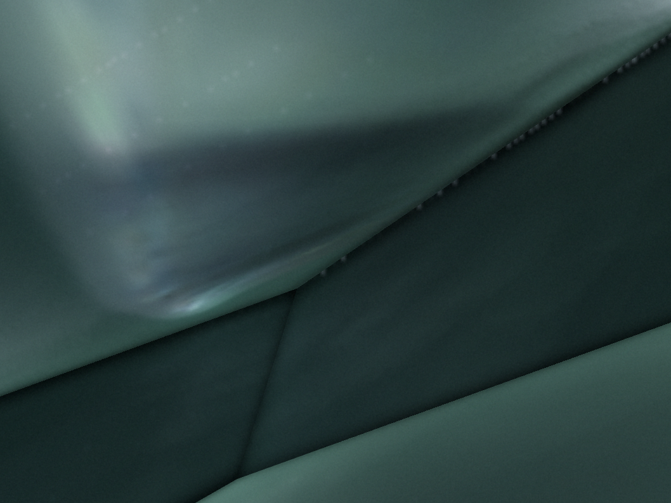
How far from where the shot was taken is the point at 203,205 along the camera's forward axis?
0.134 ft

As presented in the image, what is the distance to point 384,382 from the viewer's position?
0.06 metres

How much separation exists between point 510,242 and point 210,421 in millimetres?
96

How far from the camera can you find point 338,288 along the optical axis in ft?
0.29

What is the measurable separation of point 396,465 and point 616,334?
0.04 metres

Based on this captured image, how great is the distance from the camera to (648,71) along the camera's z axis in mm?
69

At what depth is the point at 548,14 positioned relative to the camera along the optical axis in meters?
0.04

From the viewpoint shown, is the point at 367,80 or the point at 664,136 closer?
the point at 367,80

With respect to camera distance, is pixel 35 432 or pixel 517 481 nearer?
pixel 517 481

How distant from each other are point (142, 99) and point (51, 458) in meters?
0.09

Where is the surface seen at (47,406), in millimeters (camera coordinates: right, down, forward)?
(-80, 43, 61)

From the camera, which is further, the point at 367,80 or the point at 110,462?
the point at 110,462

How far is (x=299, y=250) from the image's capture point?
0.240 feet

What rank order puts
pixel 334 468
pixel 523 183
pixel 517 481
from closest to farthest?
pixel 517 481 < pixel 334 468 < pixel 523 183

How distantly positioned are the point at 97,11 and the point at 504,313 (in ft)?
0.25

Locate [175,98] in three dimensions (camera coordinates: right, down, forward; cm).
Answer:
(-1.9, -1.8, 2.7)

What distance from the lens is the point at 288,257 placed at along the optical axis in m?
0.07

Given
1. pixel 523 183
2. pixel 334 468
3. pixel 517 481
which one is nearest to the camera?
pixel 517 481

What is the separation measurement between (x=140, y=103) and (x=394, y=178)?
0.05m

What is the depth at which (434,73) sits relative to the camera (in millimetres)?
43

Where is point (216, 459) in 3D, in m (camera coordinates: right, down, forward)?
(-0.034, 0.058, 0.067)

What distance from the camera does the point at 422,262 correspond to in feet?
0.25

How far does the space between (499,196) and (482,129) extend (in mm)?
19
